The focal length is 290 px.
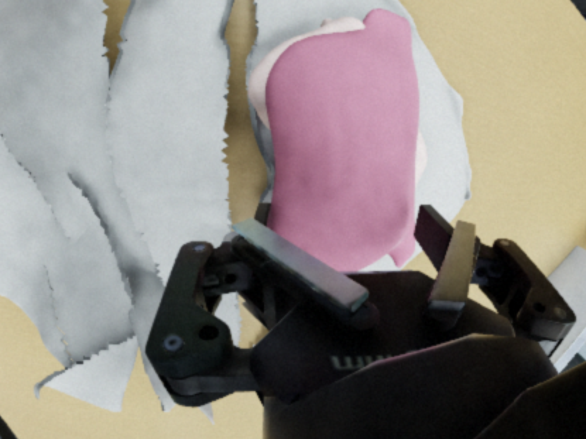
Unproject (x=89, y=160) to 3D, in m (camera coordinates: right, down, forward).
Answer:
(-0.144, -0.041, 0.168)

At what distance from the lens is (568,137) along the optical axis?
0.314 m

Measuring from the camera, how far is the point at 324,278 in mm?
82

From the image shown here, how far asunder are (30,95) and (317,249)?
0.641ft

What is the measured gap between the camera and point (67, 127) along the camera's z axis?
14.4 cm

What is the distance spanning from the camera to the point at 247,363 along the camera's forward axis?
0.239ft

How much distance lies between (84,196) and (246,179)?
124mm

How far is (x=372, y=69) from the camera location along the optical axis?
126mm

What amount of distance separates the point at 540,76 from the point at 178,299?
0.450 meters

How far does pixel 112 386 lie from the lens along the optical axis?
154mm

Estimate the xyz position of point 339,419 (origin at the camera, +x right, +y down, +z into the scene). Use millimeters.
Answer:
(7, 31, 37)

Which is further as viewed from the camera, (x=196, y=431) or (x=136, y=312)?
(x=196, y=431)

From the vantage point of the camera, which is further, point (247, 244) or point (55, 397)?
point (55, 397)

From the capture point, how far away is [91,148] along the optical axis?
0.165 meters

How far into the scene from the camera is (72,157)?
6.20 inches

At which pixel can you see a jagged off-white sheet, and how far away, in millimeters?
[58,181], 154 millimeters

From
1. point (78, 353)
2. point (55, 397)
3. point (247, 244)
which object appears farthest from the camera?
point (55, 397)

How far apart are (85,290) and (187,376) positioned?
0.540 feet
